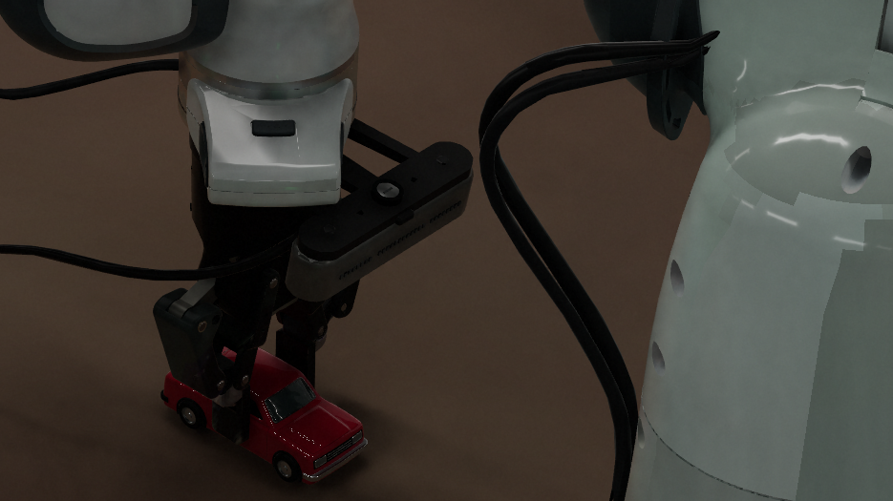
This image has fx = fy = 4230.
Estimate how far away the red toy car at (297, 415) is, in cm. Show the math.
Physical size ≈ 4.6 cm
Endpoints: (263, 458), (317, 392)
Size in pixels = √((317 - 263)² + (458 - 392)²) = 85 px
Depth = focal length × physical size / size in pixels = 4230 × 4.6 / 85 = 228.9 cm
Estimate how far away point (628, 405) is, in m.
1.418
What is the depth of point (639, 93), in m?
2.443
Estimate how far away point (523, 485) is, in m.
2.179
